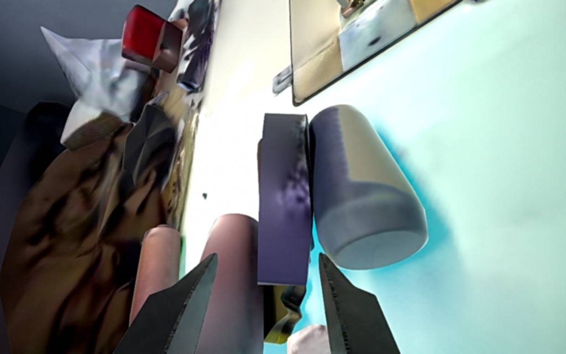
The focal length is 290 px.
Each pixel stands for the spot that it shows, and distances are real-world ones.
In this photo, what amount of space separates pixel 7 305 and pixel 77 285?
0.505 feet

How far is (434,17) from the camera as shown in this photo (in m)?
0.21

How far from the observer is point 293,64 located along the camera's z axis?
0.32m

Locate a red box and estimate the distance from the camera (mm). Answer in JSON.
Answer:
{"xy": [151, 29], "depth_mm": 701}

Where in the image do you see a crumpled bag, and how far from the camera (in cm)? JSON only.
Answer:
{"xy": [99, 76], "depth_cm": 71.9}

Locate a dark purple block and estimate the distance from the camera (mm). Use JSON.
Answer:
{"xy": [274, 256], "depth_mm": 175}

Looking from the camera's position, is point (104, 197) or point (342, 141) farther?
point (104, 197)

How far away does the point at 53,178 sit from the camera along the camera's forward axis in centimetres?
65.4

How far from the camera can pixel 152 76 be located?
0.76 meters

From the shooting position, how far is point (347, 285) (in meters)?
0.09

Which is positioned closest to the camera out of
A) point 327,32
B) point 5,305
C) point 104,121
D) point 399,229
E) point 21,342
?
point 399,229

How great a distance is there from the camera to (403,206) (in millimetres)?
140

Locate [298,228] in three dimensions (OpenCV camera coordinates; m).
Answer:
(0.009, 0.031, 0.171)

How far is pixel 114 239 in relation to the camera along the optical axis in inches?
19.37

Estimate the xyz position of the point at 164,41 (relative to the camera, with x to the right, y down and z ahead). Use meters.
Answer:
(-0.278, -0.319, 0.678)

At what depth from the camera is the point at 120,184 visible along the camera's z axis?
1.752 feet

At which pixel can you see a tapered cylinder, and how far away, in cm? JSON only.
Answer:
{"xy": [361, 211], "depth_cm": 14.0}

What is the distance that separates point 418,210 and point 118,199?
0.52m

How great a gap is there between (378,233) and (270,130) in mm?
93

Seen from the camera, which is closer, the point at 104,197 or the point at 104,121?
the point at 104,197

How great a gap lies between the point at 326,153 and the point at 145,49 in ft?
2.22
